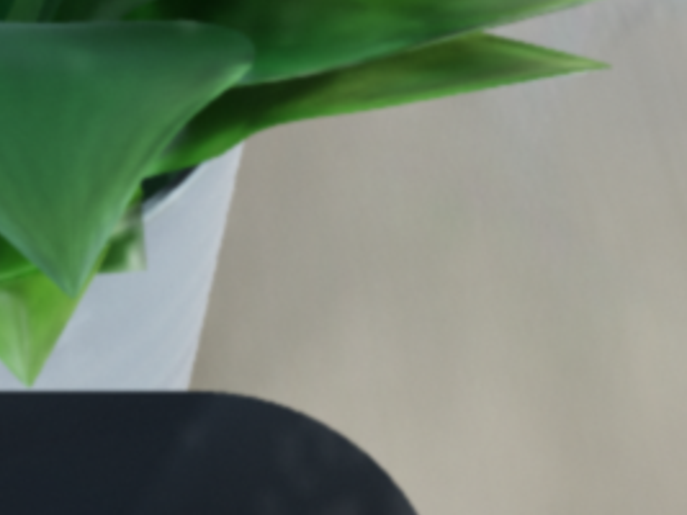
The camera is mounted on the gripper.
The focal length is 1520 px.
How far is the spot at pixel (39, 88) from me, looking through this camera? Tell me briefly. That's 18.0 centimeters.
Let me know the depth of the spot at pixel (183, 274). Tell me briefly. 25.0 centimeters.
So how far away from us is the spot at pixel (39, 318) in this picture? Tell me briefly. Its depth is about 19.8 centimeters.
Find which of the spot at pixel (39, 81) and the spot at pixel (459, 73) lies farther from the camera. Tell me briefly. The spot at pixel (459, 73).
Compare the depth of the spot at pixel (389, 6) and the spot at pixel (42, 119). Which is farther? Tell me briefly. That's the spot at pixel (389, 6).
